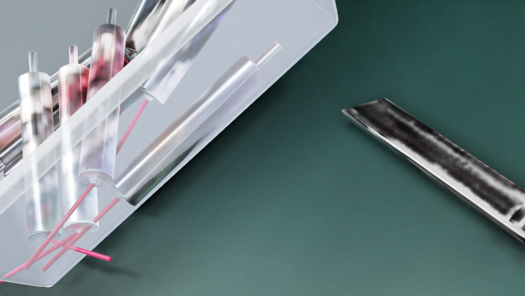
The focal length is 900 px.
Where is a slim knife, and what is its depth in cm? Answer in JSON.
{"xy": [492, 188], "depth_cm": 22.2}
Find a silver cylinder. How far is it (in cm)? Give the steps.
Pixel: (37, 85)
Edge pixels: (20, 106), (52, 104)
Span in the image = √((52 - 20)² + (106 - 104)²) = 32 px
Real span ≈ 1.1 cm
Depth = focal length · real span / span in the image = 900 · 1.1 / 32 = 30.9 cm
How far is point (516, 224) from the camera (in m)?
0.212
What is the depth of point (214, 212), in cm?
27.7
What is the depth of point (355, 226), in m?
0.246
